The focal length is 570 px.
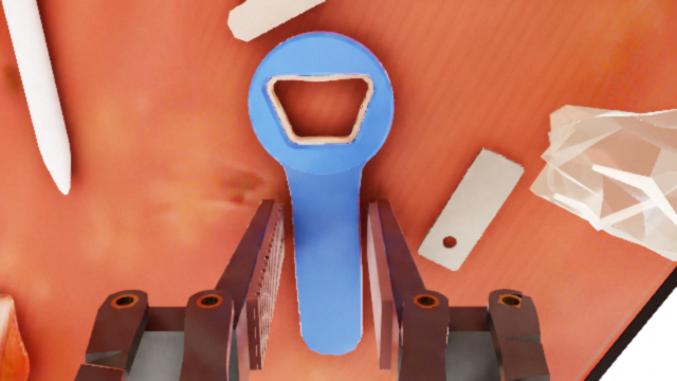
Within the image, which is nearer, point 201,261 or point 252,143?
point 252,143

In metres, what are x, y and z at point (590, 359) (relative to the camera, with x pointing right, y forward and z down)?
(0.103, 0.233, 0.069)

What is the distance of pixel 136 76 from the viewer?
202mm

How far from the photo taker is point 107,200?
22.1 centimetres

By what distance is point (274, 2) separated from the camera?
183 millimetres

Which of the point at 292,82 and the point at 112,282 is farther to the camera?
the point at 112,282

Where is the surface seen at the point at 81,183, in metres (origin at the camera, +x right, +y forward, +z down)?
(-0.098, 0.219, -0.003)

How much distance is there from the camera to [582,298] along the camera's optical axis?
0.223m

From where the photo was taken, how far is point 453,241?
0.715 ft

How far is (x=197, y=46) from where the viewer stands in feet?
0.646

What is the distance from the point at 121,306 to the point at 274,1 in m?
0.106

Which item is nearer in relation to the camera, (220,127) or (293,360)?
(220,127)

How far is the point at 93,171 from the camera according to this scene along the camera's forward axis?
217mm

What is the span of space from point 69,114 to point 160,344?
11.7 centimetres

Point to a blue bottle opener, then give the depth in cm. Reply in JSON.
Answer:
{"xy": [330, 266], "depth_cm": 21.3}

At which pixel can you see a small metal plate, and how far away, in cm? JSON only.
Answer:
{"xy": [486, 169], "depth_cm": 20.4}

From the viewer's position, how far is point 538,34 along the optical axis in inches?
7.39

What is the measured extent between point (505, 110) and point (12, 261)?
8.00 inches

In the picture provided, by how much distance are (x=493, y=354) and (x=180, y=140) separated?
0.135 m

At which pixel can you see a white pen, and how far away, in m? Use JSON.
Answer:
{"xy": [32, 64], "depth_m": 0.192}
